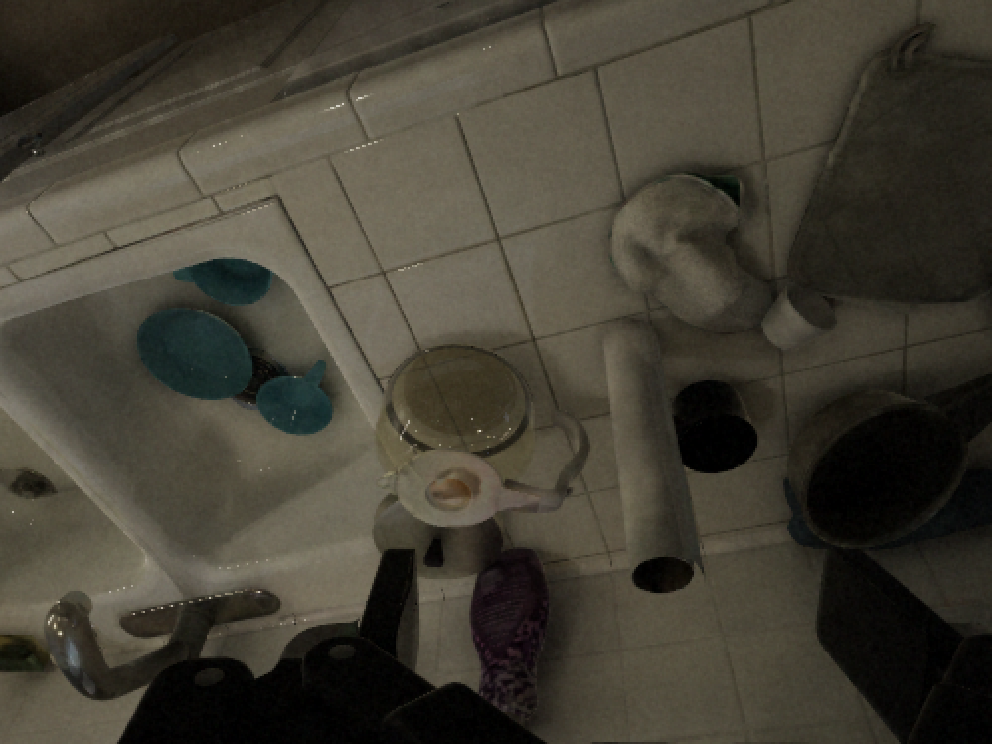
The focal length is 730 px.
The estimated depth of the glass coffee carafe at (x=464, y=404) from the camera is 0.637 metres.
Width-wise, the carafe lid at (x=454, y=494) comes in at 0.118 metres.
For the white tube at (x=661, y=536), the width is 0.050 metres.
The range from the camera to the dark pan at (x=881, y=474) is 0.781 metres.
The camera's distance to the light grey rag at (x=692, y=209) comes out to 0.593 metres.
